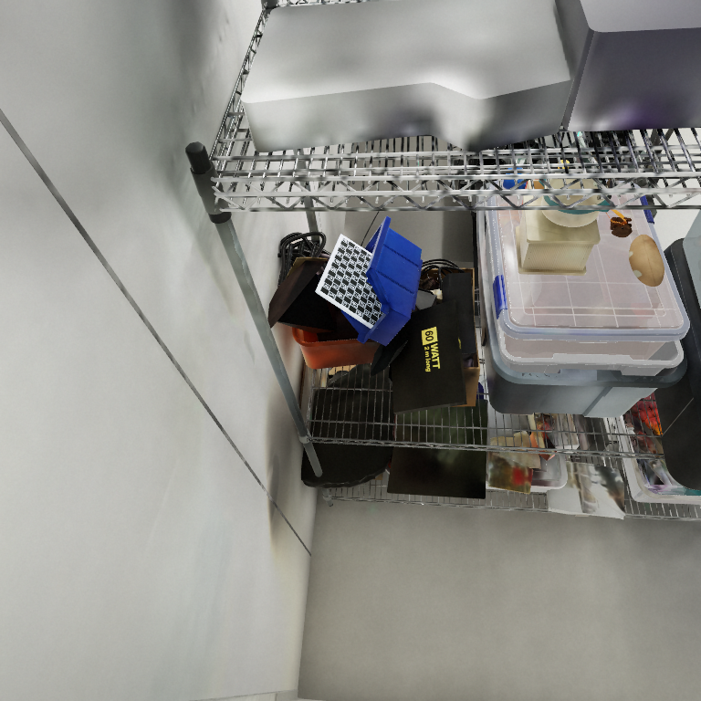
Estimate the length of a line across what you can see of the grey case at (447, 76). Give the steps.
True size ≈ 39.9 cm
Edges: (248, 76), (574, 76)
Size in the image = 574 - 248 = 326 px
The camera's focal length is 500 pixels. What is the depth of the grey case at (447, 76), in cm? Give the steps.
Depth = focal length · true size / size in the image = 500 · 39.9 / 326 = 61.2 cm
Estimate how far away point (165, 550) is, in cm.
69.6
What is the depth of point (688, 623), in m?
1.634
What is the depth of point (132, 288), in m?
0.604
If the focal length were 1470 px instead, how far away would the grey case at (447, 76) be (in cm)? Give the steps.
Depth = focal length · true size / size in the image = 1470 · 39.9 / 326 = 179.9 cm
